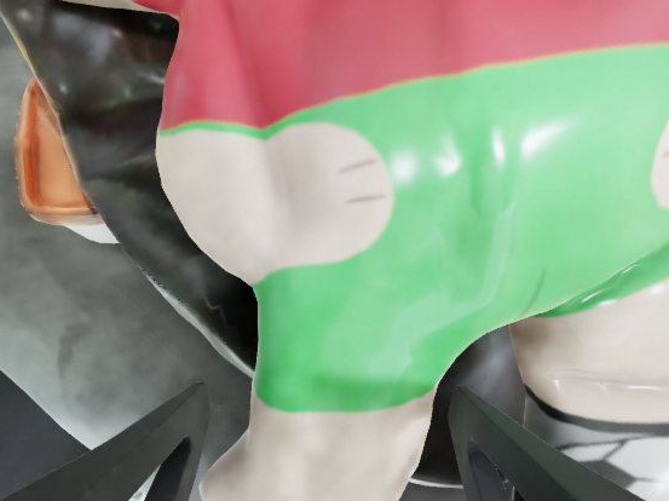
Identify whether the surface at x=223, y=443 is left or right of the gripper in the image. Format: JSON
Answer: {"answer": "left"}
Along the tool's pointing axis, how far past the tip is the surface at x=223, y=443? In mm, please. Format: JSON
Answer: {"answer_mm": 47}
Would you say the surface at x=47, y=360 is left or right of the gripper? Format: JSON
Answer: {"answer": "left"}
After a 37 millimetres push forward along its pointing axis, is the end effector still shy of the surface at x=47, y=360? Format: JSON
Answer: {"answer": true}
